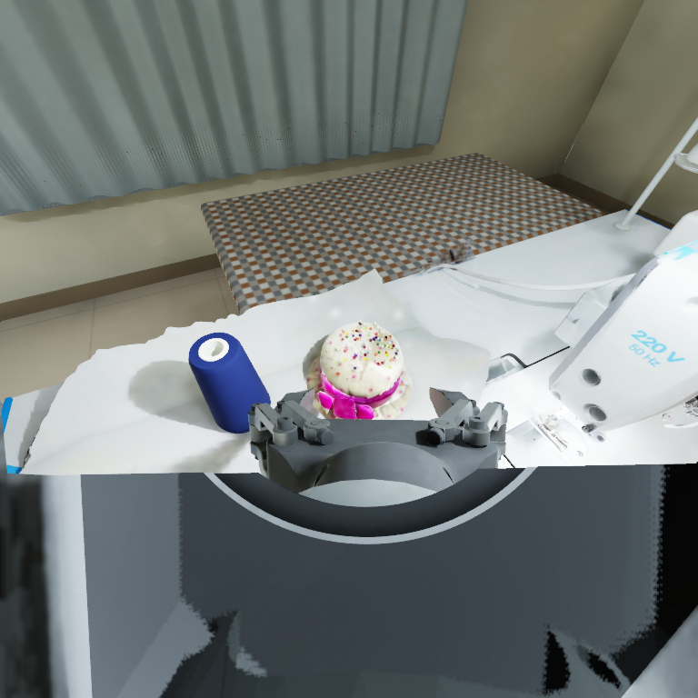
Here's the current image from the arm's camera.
Query: Distance of the thread stand near (680,160) from camera < 29 cm? Write 1 for yes and 0 for no.
Result: 0
Query: Work out how far the navy thread cone near (229,400) is from the camera's viewpoint. Tell me briefly.
Result: 27.6 cm from the camera.
Query: Which is the closer of the two, point (76,68) or point (160,148)? Answer in a sentence.
Result: Point (76,68) is nearer the lens.
Query: How far does point (393,344) lie from the point of view of this shot? Tell me briefly.
Result: Close to 32.5 cm.
Query: Of point (235,48) and point (407,45), which one is farther from the camera? Answer in a sentence.
Result: Point (407,45) is farther.
Query: How far away from the viewer does point (6,119) sit? Answer in a sentence.
Result: I'd estimate 105.2 cm.
